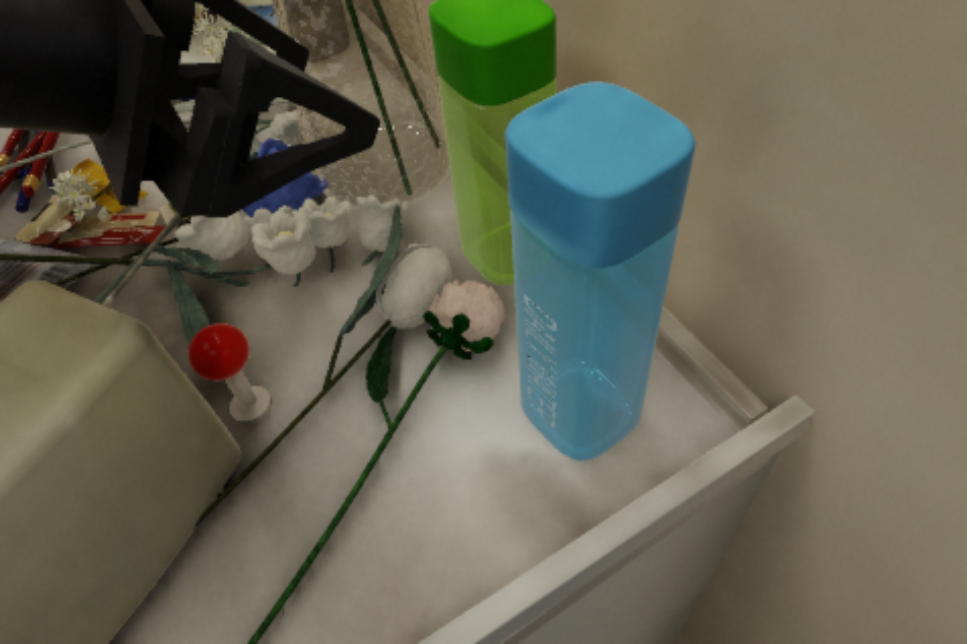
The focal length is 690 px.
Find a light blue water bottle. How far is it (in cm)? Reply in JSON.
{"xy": [565, 360], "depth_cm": 31.5}
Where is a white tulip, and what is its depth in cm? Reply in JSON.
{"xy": [393, 283], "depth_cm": 43.1}
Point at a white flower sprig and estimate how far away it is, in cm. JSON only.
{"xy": [68, 185], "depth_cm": 51.4}
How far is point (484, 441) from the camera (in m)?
0.40
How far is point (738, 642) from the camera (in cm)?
59.9
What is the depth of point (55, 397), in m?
0.27
